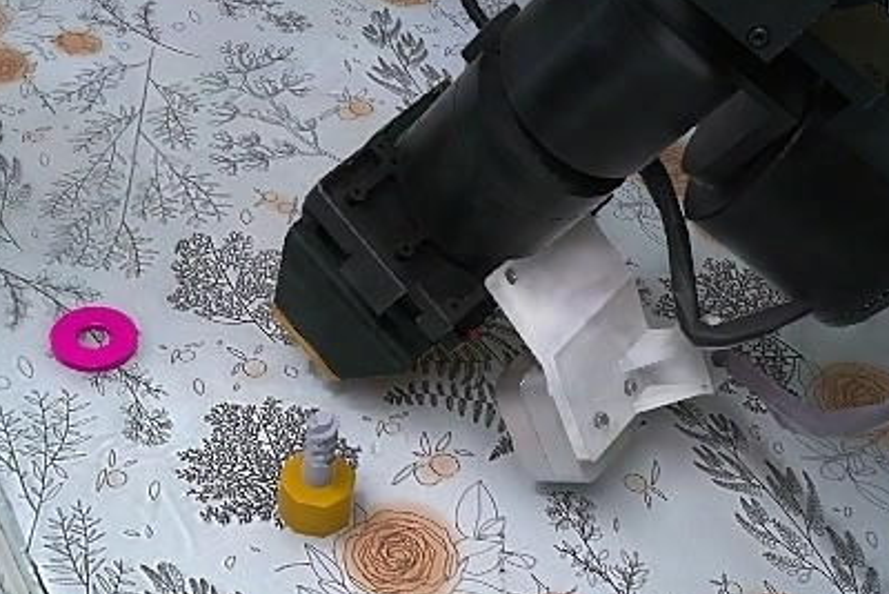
**how wide would u say the big washer is
(Unit: meters) Round it.**
Approximately 0.03 metres

